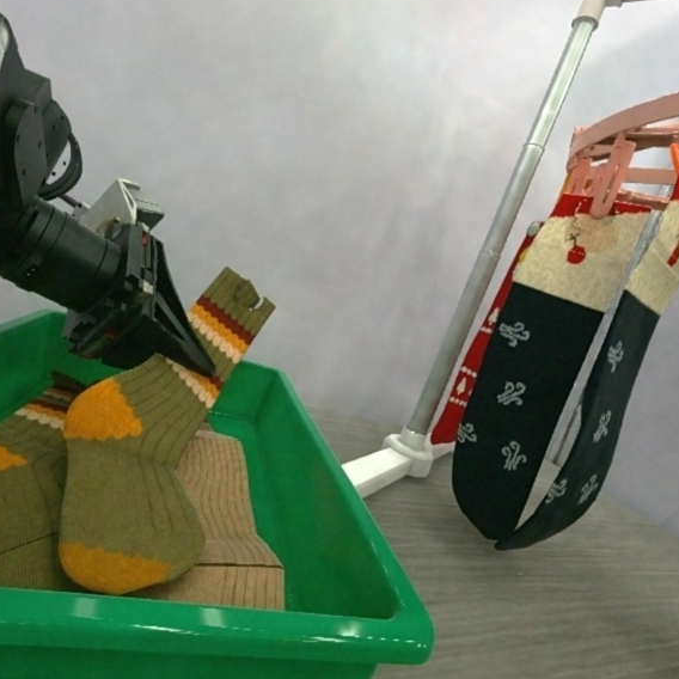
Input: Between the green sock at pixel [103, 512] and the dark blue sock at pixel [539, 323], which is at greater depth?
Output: dark blue sock
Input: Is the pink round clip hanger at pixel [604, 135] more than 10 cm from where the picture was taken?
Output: yes
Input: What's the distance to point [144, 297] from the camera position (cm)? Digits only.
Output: 27.9
